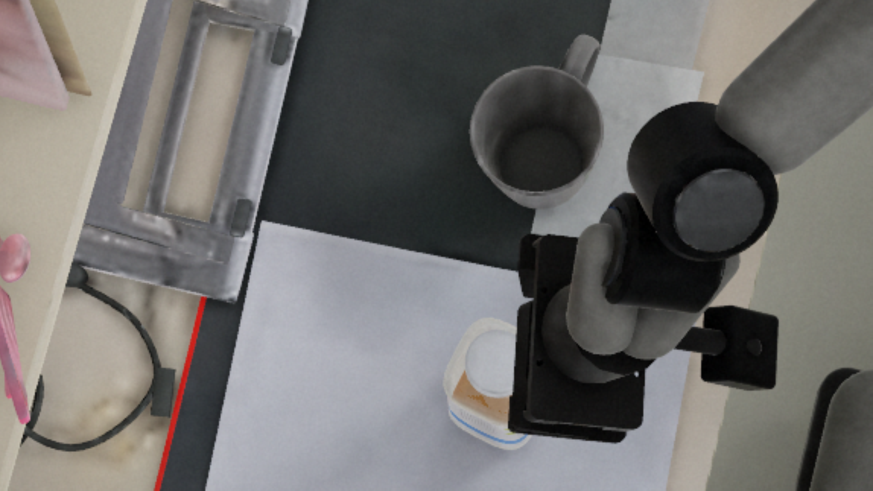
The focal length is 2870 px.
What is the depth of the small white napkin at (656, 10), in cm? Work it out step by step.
Physical span ≈ 6.3 cm
Opposite edges: (611, 1), (703, 21)
Apparent span = √((703 - 611)² + (21 - 1)²) = 94 px
Depth = focal length × physical span / apparent span = 2870 × 6.3 / 94 = 192.4 cm
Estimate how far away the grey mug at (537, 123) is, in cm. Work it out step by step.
Physical span ≈ 8.3 cm
Opposite edges: (470, 127), (601, 120)
Apparent span = √((601 - 470)² + (127 - 120)²) = 131 px
Depth = focal length × physical span / apparent span = 2870 × 8.3 / 131 = 181.8 cm
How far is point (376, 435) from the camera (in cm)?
187.9
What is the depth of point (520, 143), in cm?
191.0
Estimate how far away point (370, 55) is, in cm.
193.2
